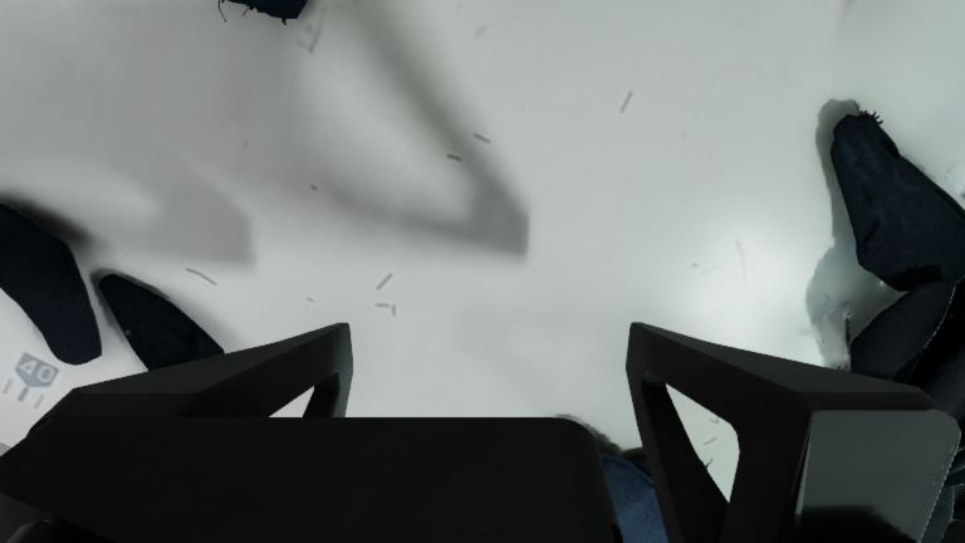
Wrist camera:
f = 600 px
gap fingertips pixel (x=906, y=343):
12 centimetres
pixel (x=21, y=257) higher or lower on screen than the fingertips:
higher
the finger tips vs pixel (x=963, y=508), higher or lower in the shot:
higher
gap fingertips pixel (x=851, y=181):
11 centimetres
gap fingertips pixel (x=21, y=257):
13 centimetres
